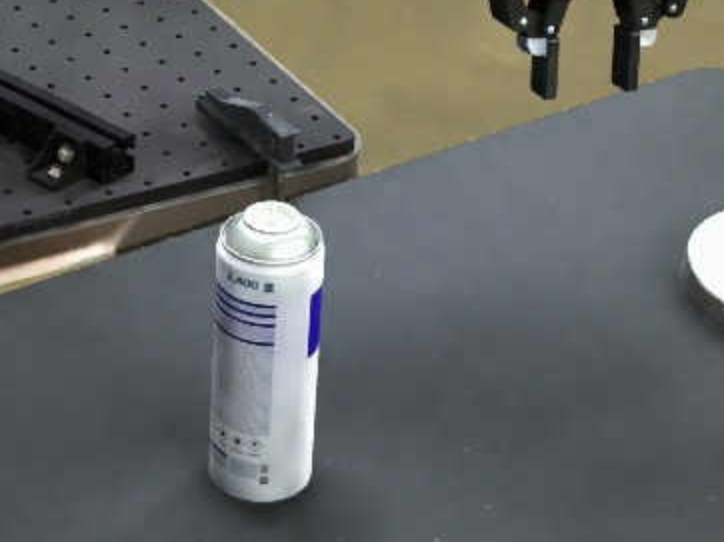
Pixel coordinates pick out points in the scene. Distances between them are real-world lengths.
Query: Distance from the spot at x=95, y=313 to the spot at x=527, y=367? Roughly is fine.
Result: 1 foot
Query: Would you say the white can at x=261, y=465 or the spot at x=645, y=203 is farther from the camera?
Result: The spot at x=645, y=203
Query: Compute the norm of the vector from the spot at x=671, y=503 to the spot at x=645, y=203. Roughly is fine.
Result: 1 foot
